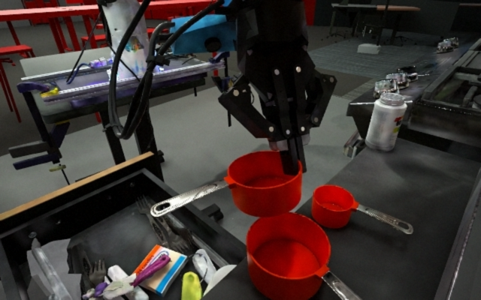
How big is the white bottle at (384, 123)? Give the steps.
Physical size ≈ 10.9 cm
Edges: (376, 149), (394, 93)
Size in pixels = √((394 - 376)² + (149 - 93)²) = 59 px
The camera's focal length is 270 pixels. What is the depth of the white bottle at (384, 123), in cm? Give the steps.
Depth = focal length · physical size / size in pixels = 270 · 10.9 / 59 = 49.9 cm
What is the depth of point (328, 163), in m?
1.987
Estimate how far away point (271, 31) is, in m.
0.237
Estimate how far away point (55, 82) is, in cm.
90.1
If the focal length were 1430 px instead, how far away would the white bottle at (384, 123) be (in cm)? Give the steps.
Depth = focal length · physical size / size in pixels = 1430 · 10.9 / 59 = 264.2 cm
